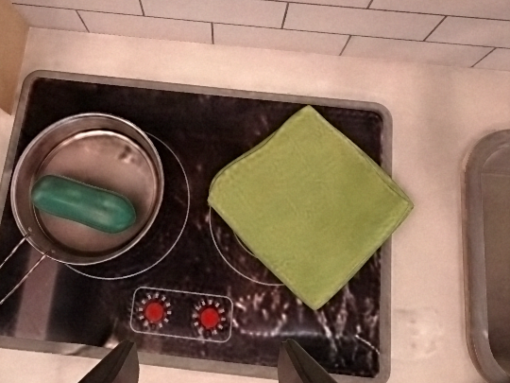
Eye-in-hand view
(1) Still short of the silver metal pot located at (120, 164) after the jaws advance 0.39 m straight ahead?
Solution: No
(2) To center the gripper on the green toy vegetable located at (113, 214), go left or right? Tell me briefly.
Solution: I'd say left.
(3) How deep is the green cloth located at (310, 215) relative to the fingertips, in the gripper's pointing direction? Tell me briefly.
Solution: Approximately 0.185 m.
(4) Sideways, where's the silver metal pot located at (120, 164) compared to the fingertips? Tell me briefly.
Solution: Something like 0.064 m left.
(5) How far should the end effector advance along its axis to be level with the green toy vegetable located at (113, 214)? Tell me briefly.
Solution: Approximately 0.171 m.
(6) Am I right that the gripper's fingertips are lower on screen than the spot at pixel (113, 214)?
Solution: Yes.
